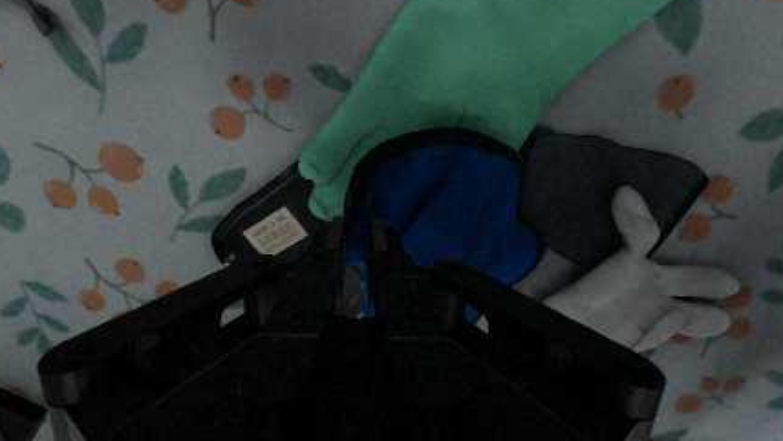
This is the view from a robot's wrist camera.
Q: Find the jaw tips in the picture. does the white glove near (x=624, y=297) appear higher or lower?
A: The white glove near (x=624, y=297) is lower in the picture.
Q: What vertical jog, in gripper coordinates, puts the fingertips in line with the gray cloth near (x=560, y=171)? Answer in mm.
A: The gripper should go 17 millimetres up.
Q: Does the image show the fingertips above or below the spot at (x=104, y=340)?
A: In the image, the fingertips are above the spot at (x=104, y=340).
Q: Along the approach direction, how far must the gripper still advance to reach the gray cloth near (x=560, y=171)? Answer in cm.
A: Roughly 7.2 centimetres ahead of the tips.
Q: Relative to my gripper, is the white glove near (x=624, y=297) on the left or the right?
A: Easy: right.
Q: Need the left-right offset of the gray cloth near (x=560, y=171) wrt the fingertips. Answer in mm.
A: From here, 132 millimetres right.
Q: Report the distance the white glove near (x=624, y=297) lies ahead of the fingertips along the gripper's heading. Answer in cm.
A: About 7.2 centimetres along the axis.
